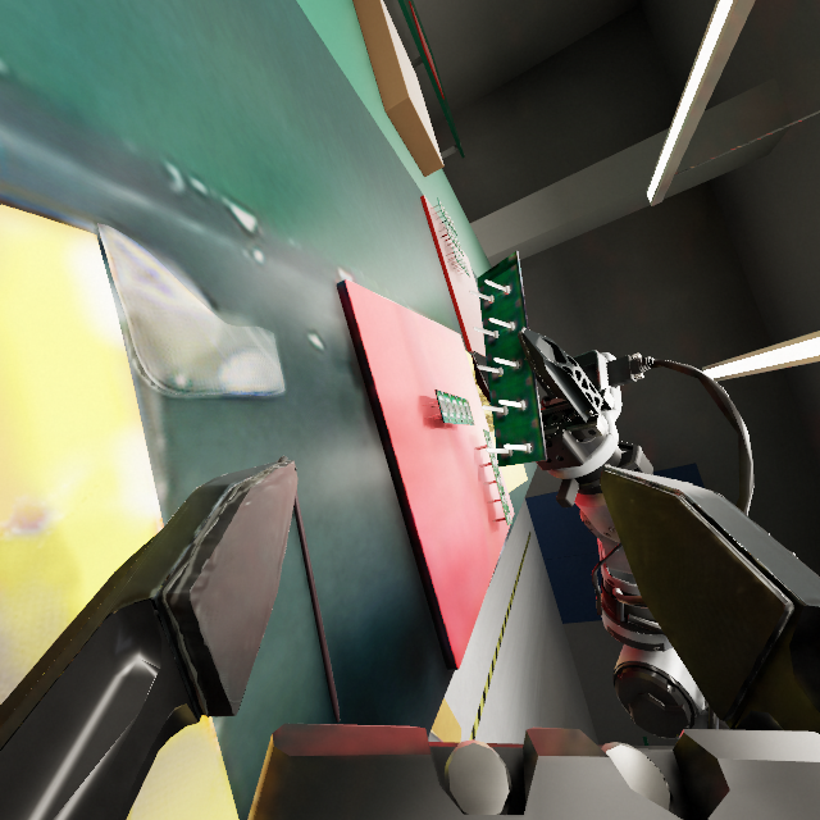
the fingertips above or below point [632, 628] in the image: above
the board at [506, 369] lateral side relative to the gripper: right
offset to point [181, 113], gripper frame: left: 157 millimeters, up: 129 millimeters and forward: 214 millimeters
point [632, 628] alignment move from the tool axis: right: 186 millimeters and down: 260 millimeters
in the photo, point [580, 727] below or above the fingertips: below
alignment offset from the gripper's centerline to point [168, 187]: left: 148 millimeters and up: 83 millimeters
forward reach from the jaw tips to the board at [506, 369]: 183 millimeters
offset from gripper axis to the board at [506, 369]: right: 60 millimeters and down: 31 millimeters
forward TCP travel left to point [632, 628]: 149 millimeters
